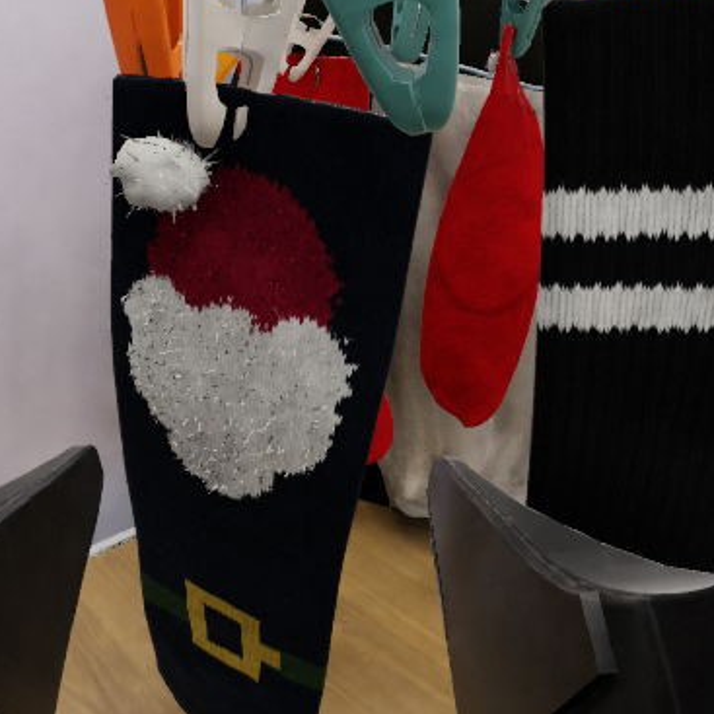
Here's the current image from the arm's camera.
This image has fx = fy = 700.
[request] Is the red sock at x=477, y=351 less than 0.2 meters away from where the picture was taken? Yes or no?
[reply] No.
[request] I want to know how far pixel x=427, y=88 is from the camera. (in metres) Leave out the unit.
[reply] 0.087
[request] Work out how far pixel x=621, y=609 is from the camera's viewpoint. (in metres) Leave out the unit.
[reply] 0.065
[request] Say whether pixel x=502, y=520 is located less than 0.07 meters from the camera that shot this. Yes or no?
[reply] No.
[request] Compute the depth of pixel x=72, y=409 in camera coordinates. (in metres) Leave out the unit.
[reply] 0.502
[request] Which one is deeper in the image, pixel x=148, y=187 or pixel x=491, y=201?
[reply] pixel x=491, y=201
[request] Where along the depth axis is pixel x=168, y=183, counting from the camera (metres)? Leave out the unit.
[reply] 0.121
